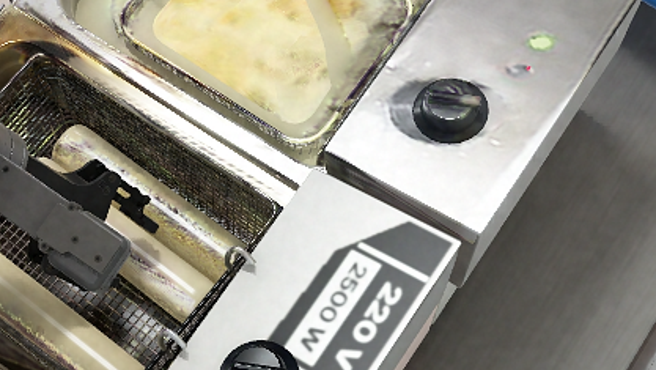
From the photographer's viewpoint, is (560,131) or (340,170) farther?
(560,131)

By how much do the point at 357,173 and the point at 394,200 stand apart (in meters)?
0.032

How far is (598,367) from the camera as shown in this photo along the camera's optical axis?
1.261 meters

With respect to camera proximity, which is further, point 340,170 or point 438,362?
point 438,362

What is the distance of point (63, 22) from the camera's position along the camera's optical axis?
1200 millimetres

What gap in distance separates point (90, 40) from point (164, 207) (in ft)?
0.494

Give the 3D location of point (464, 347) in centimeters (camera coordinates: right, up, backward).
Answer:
(11.7, -13.9, -126.4)

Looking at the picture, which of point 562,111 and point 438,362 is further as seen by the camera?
point 438,362

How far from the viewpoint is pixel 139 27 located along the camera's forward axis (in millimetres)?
1250

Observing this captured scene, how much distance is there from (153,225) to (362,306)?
20.3 centimetres

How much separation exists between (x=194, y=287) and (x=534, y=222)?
1.091 ft

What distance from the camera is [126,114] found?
1182mm

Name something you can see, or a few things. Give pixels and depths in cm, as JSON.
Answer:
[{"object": "food", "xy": [211, 24], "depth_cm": 125.3}]

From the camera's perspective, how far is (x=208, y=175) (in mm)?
1132

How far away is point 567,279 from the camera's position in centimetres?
129.1

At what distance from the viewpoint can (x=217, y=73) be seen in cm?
123.5

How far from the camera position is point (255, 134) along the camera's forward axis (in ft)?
3.833

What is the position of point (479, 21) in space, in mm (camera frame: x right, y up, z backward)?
(112, 121, -1101)
